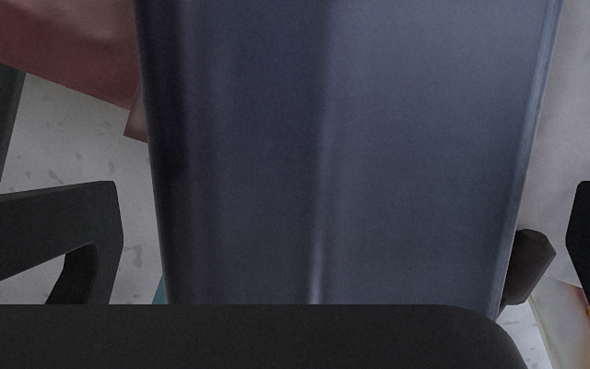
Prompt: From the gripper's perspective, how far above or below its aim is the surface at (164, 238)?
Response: Down: 0.4 in.

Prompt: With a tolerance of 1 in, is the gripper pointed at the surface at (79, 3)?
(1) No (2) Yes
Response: 1

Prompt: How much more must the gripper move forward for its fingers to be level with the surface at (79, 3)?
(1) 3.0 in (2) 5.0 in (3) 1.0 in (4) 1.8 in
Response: 4

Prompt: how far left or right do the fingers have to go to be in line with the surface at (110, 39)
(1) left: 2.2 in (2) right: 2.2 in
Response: 1

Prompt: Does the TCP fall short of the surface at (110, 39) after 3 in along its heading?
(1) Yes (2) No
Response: 2

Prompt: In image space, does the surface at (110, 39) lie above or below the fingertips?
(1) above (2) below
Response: 1

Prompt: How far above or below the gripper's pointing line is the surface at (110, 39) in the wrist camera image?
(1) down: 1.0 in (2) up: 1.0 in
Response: 2

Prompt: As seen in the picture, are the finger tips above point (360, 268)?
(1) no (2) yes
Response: 2

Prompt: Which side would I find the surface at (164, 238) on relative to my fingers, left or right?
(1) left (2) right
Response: 1

